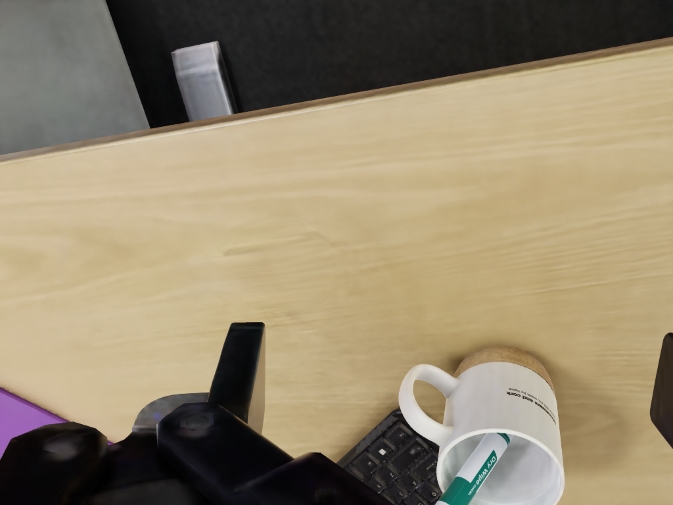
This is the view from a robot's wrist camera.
- the spot at <114, 435> camera range: 73.6 cm
- the spot at <589, 281>–the marker located at <470, 479> distance: 17.4 cm
- depth to the marker located at <470, 479>: 52.6 cm
